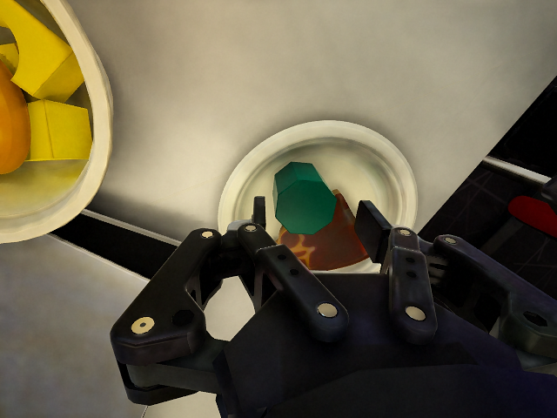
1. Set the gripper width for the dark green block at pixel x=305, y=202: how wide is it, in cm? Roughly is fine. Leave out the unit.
4
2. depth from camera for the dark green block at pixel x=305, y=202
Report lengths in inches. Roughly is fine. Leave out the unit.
7
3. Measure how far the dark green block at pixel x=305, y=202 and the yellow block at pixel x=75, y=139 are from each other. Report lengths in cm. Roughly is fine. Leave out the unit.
14
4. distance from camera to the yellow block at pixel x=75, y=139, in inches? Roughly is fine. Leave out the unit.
6
